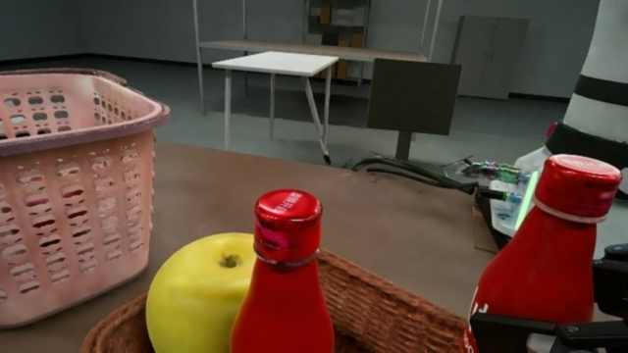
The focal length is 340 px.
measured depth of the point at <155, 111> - 30.9 cm
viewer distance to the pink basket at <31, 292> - 28.5 cm
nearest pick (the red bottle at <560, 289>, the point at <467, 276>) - the red bottle at <560, 289>
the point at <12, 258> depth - 26.2 cm
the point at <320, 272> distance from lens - 31.8 cm
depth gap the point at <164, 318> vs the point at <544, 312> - 4.3 cm
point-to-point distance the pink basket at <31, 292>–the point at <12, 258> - 4.2 cm
